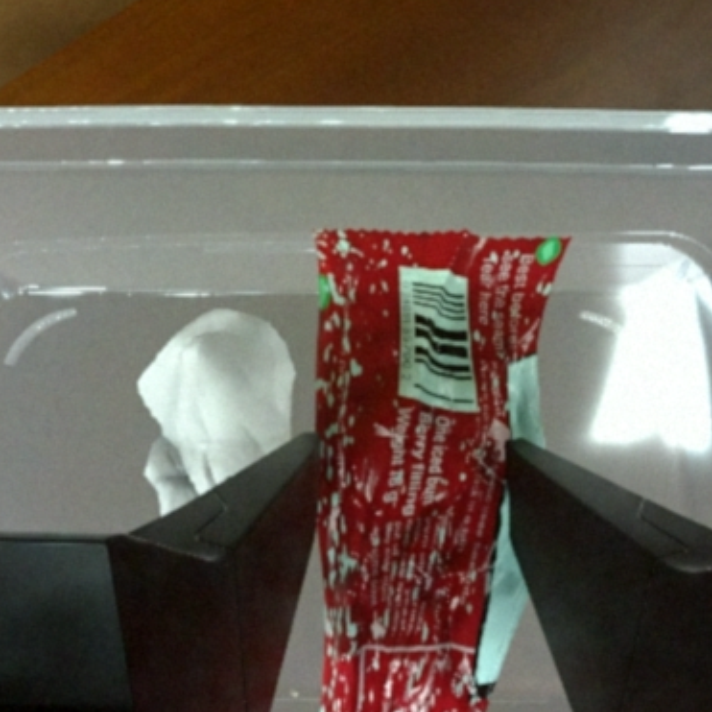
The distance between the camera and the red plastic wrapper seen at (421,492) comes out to 10.1cm.
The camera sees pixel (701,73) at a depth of 23.6cm.
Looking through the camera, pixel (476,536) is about 9.8cm away.
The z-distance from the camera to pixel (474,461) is 10.1cm.
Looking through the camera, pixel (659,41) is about 24.0cm away.
